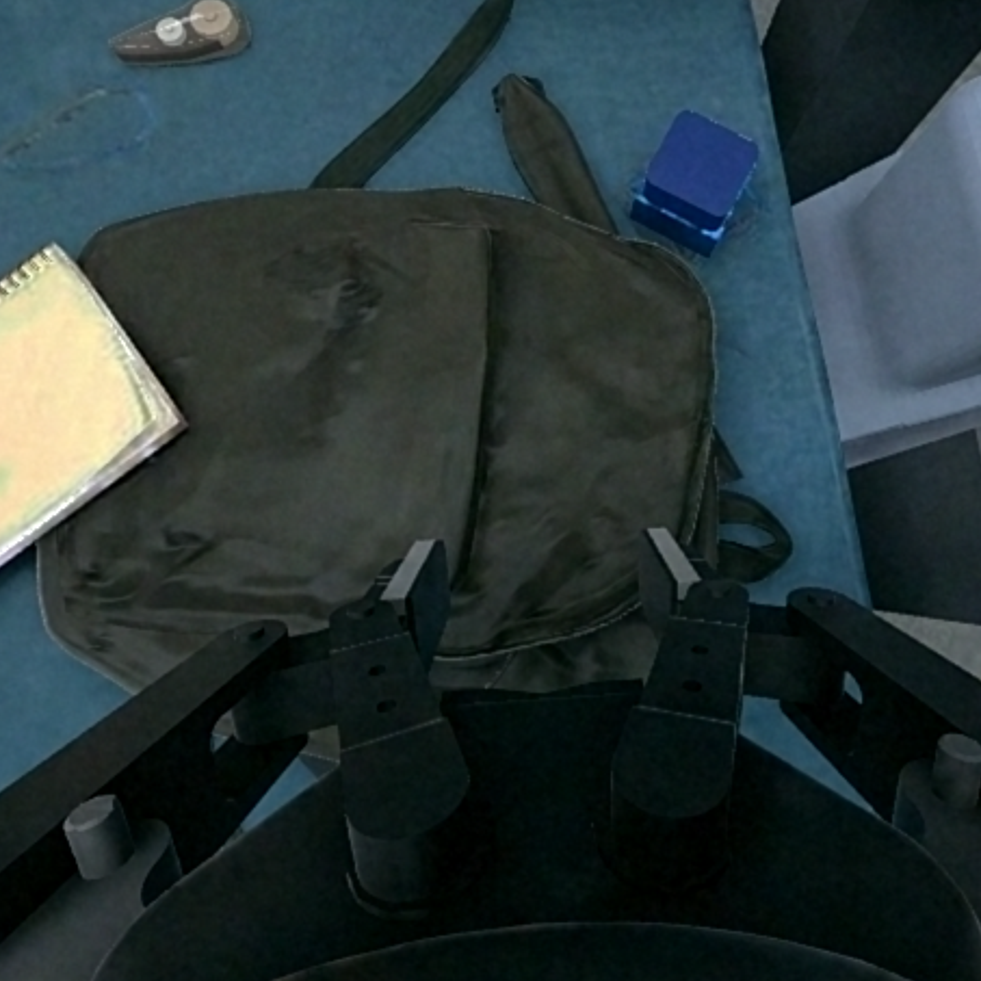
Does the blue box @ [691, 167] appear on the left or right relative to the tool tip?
Hmm, right.
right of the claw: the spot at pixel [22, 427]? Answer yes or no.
no
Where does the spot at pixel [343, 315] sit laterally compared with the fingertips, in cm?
About 12.0 cm left.
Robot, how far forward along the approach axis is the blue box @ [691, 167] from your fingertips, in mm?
256 mm in the pointing direction.
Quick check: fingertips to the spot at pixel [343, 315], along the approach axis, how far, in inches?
That'd be 8.9 in.
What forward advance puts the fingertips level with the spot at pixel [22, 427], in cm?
20.7 cm forward.
